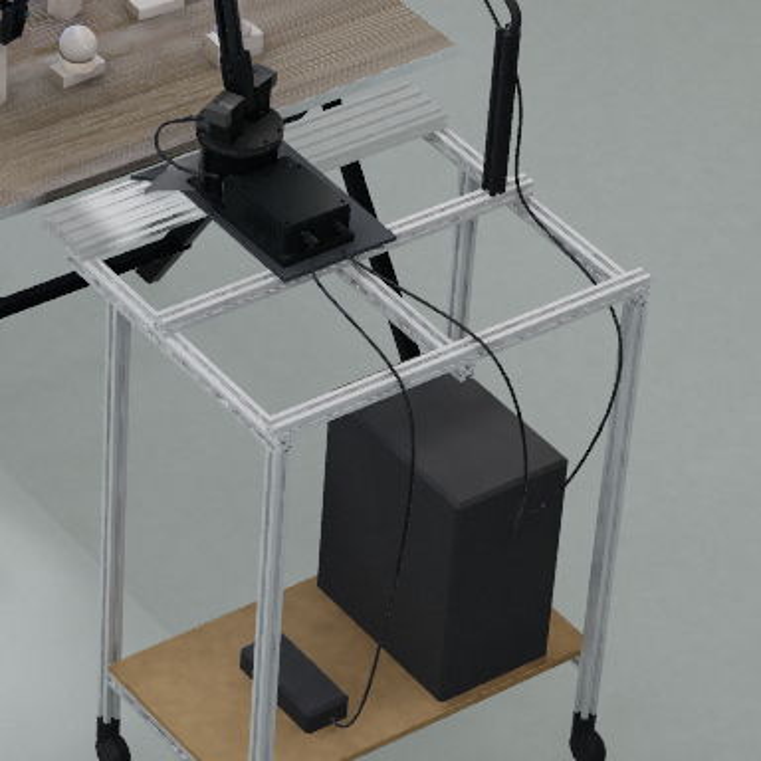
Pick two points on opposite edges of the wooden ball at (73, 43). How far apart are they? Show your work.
Actual size ≈ 4.3 cm
Endpoints: (59, 43), (97, 43)
Size in pixels = 97 − 59 = 38 px
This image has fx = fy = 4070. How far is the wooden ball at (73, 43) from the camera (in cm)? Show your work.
Distance = focal length × actual size / size in pixels = 4070 × 4.3 / 38 = 460.6 cm
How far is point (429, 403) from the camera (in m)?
4.655
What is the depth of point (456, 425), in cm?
462.7
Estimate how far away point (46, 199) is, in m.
4.503
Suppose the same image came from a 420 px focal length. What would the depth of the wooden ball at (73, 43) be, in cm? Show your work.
Distance = focal length × actual size / size in pixels = 420 × 4.3 / 38 = 47.5 cm
